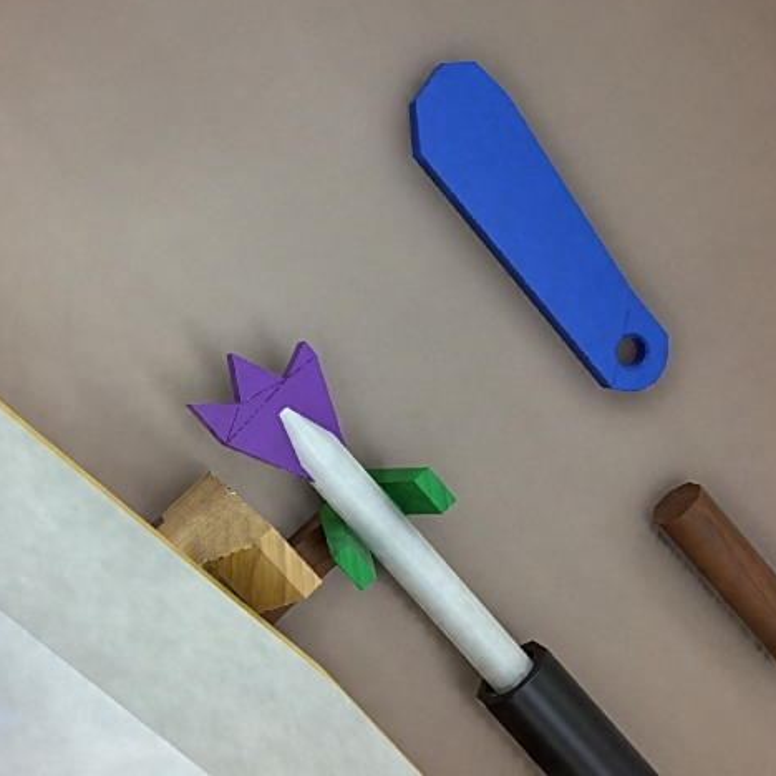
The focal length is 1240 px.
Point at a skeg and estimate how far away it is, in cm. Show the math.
Position in the image: (514, 198)
Edges: (424, 82), (662, 372)
Size in the image = sqrt((662 - 424)^2 + (372 - 82)^2) = 375 px
Real size: about 11.1 cm
Depth = focal length * real size / size in the image = 1240 * 11.1 / 375 = 36.7 cm
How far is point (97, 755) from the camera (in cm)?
20.4
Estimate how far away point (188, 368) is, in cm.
34.8
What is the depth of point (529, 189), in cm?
35.8
